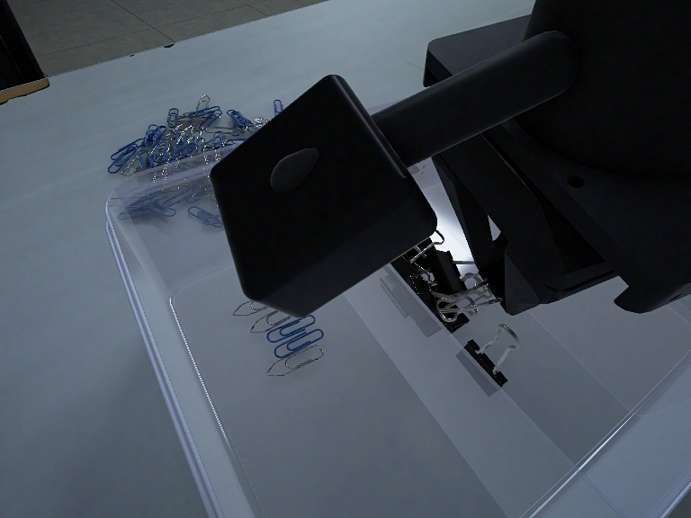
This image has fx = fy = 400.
How far is the black binder clip at x=496, y=282 from where the picture was taken? approximately 195 millimeters
For this image, determine the depth of point x=111, y=326. approximately 207 millimeters
Along the viewing direction, how far away is point x=595, y=66? approximately 82 millimeters
